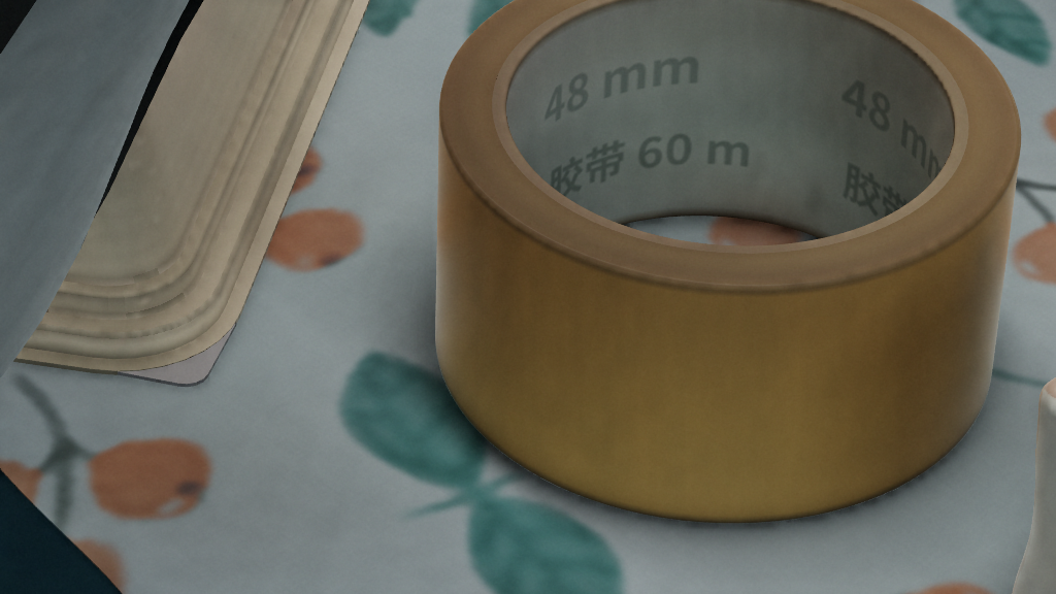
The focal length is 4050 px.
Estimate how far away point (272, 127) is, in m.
0.750
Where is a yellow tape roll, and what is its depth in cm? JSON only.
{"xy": [780, 104], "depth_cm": 72.5}
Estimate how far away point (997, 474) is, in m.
0.686
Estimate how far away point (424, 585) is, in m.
0.659
